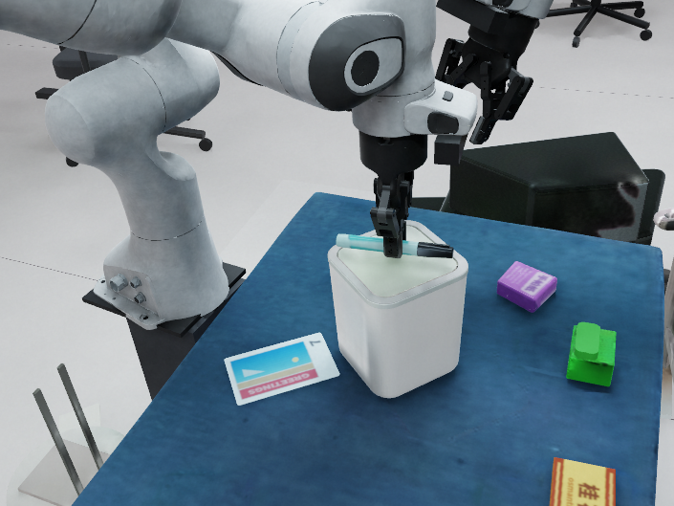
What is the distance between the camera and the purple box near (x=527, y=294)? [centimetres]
~101.7 centimeters
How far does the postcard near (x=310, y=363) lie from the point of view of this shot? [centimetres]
~96.9 centimeters
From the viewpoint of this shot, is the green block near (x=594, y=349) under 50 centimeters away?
No
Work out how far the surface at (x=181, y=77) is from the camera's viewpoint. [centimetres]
~90.1 centimeters
